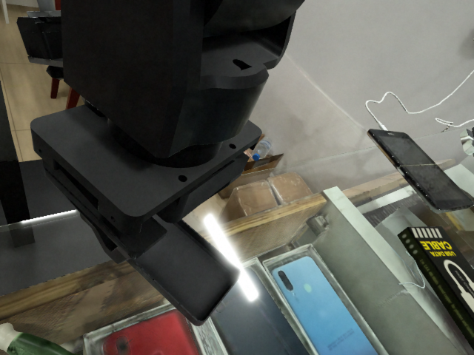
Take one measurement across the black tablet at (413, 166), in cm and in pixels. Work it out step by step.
Real span ≈ 19.1 cm
Edges: (378, 129), (456, 210)
Apparent span = √((456 - 378)² + (210 - 129)²) = 112 px
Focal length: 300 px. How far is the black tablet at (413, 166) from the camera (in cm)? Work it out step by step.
Distance from the camera = focal length · real span / apparent span = 300 · 19.1 / 112 = 51.2 cm
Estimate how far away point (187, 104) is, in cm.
9.5
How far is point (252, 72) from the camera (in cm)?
11.3
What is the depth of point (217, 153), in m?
0.152
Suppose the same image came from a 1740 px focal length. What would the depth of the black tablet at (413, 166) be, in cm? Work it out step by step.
Distance from the camera = focal length · real span / apparent span = 1740 · 19.1 / 112 = 296.7 cm
